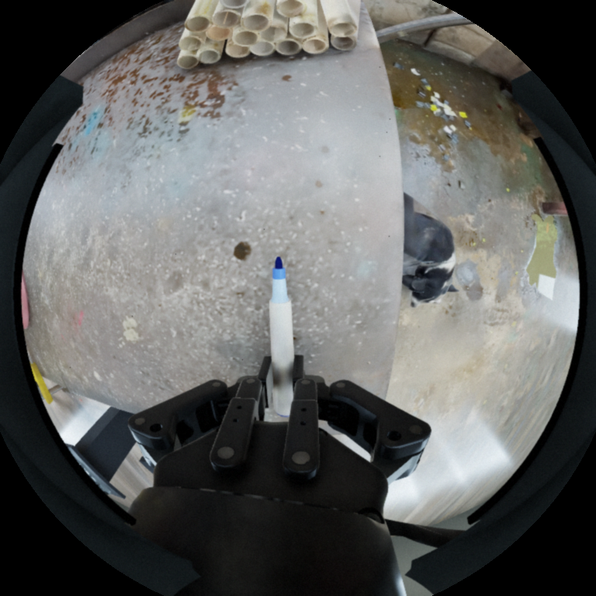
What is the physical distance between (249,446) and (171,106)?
10.07 inches

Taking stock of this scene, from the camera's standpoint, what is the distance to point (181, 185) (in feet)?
0.49

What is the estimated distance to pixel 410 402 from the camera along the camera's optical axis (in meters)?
1.13

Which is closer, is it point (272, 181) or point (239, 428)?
point (239, 428)

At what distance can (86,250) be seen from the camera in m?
0.16

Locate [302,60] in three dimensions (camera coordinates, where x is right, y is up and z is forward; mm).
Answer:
(4, 207, 117)

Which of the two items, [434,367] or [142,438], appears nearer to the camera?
[142,438]

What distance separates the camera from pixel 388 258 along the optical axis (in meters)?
0.16

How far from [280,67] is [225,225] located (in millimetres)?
154

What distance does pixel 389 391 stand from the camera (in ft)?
3.62

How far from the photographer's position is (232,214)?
0.16m

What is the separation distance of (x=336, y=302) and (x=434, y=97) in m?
1.34

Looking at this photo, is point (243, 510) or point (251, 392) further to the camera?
point (251, 392)

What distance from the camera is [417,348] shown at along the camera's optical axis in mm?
1034

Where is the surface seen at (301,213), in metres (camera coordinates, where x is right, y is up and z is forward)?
(0.003, 0.062, 0.157)

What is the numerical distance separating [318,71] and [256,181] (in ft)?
0.39

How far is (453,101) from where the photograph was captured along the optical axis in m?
0.67

